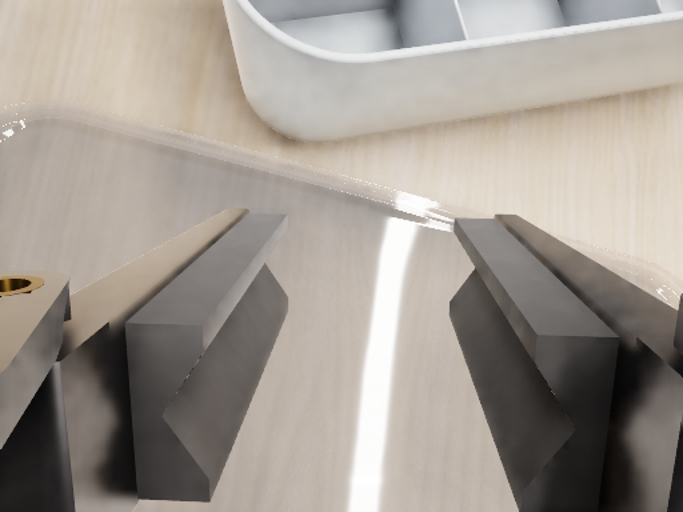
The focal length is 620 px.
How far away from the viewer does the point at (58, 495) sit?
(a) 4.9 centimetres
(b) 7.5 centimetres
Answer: a
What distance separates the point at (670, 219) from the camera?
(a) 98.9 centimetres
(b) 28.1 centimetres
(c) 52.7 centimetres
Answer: b
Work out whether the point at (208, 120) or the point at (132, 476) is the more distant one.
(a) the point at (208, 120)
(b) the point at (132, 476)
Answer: a
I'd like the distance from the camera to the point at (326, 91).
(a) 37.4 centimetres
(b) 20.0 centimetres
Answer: b
